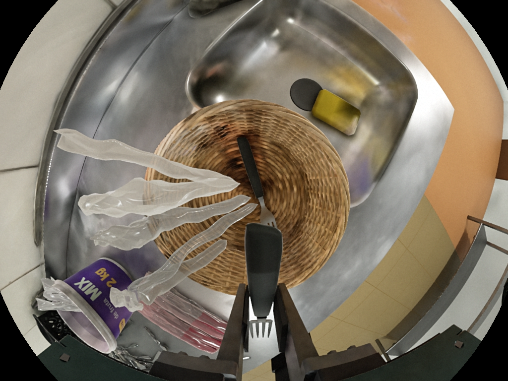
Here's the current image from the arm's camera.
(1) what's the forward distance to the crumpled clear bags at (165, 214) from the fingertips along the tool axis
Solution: 8.9 cm
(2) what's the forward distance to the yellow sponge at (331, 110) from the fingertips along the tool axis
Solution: 26.8 cm
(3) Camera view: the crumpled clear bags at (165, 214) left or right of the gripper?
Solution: left
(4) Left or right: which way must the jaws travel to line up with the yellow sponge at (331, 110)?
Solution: right
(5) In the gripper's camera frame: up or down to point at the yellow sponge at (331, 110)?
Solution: up
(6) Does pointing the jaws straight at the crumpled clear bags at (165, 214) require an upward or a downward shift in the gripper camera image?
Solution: up
